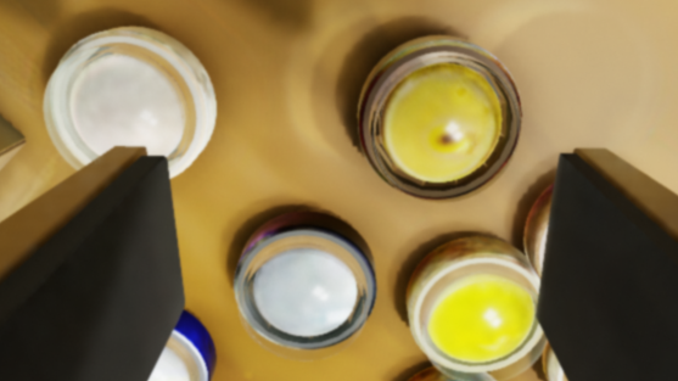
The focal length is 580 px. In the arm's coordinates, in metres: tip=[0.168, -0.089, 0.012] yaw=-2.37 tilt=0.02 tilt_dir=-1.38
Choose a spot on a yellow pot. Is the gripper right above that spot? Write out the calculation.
Yellow pot: at (459, 127)
Going straight down, the gripper lands at: (354, 109)
Offset right in the picture ≈ 0.023 m
Offset up in the picture ≈ 0.000 m
Picture right, in the arm's axes = (cos(yaw), sin(yaw)) = (cos(-2.37), sin(-2.37)) = (-0.717, -0.697)
Picture up, in the arm's axes = (-sin(yaw), cos(yaw)) = (0.697, -0.717)
Move = offset right * picture right + offset up * picture up = 0.023 * (-0.717, -0.697) + 0.000 * (0.697, -0.717) = (-0.016, -0.016) m
Target = tip + move = (0.168, -0.089) + (-0.016, -0.016) = (0.152, -0.105) m
Distance to move = sqrt((-0.016)^2 + (-0.016)^2) = 0.023 m
Lined up (within 0.02 m)? 0.023 >= 0.02, so no
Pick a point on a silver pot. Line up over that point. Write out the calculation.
Silver pot: at (275, 306)
Going straight down, the gripper lands at: (354, 109)
Offset right in the picture ≈ -0.020 m
Offset up in the picture ≈ -0.048 m
Picture right, in the arm's axes = (cos(yaw), sin(yaw)) = (cos(-2.37), sin(-2.37)) = (-0.717, -0.697)
Picture up, in the arm's axes = (-sin(yaw), cos(yaw)) = (0.697, -0.717)
Move = offset right * picture right + offset up * picture up = -0.020 * (-0.717, -0.697) + (-0.048) * (0.697, -0.717) = (-0.019, 0.048) m
Target = tip + move = (0.168, -0.089) + (-0.019, 0.048) = (0.149, -0.041) m
Distance to move = sqrt((-0.019)^2 + 0.048^2) = 0.052 m
Already lined up (within 0.02 m)? 0.052 >= 0.02, so no
